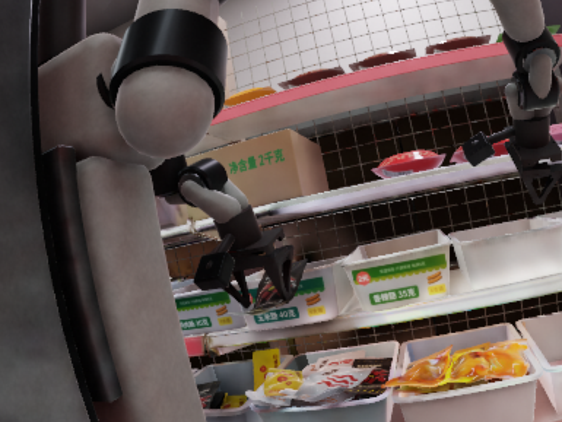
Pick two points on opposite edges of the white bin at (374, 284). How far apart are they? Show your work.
Actual size ≈ 18.1 cm
Edge pixels: (350, 283), (449, 261)
Size in pixels = √((449 - 350)² + (283 - 261)²) = 101 px
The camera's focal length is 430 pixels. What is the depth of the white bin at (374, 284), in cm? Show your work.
Depth = focal length × actual size / size in pixels = 430 × 18.1 / 101 = 77.1 cm
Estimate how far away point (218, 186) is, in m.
0.557
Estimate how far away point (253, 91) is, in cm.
92.8
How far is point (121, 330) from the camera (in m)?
0.324
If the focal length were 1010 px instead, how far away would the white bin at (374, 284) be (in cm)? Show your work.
Depth = focal length × actual size / size in pixels = 1010 × 18.1 / 101 = 181.0 cm
